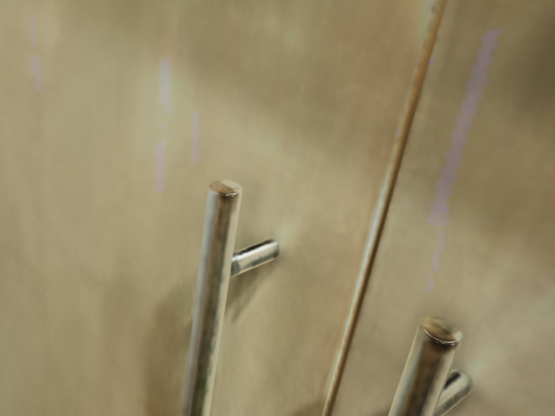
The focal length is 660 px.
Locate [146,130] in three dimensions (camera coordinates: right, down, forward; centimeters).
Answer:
(-6.3, -3.7, 31.5)

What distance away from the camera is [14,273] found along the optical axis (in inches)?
19.34

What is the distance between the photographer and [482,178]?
0.194 meters

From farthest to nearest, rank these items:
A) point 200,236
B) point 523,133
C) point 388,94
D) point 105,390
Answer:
point 105,390, point 200,236, point 388,94, point 523,133

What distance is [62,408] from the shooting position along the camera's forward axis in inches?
19.26

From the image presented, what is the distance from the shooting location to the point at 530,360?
7.80 inches

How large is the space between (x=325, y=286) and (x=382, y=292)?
0.088 ft

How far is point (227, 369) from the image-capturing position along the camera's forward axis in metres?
0.316

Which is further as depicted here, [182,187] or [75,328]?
[75,328]

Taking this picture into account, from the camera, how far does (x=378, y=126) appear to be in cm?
21.6

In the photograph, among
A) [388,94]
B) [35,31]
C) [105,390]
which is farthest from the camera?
[105,390]

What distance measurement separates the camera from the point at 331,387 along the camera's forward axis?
0.872 feet

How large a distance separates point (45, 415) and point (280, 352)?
0.319 m

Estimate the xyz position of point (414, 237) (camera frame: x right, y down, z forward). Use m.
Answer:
(0.045, 0.010, 0.217)

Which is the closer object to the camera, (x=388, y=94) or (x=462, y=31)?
(x=462, y=31)

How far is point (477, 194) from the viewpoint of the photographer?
7.75 inches

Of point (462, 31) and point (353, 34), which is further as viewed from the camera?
point (353, 34)

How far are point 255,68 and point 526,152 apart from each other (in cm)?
10.9

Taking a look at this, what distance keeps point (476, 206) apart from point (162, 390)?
0.235 m

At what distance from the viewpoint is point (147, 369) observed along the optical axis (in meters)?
0.375

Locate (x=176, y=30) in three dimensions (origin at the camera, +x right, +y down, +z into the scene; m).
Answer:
(-0.043, -0.076, 0.279)

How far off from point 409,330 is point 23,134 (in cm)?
29.5

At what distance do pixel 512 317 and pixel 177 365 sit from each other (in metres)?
0.201
